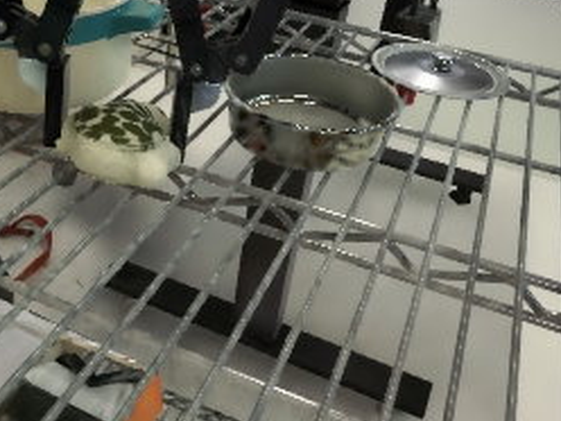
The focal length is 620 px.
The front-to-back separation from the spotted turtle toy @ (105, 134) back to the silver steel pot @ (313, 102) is 14.7 cm.
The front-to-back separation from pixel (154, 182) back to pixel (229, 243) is 115.3 cm.
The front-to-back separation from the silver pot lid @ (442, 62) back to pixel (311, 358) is 60.8 cm.
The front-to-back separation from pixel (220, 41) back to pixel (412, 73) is 19.0 cm.
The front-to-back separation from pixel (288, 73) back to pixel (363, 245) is 108.3 cm.
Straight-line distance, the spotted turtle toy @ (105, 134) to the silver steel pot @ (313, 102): 17.8 cm.
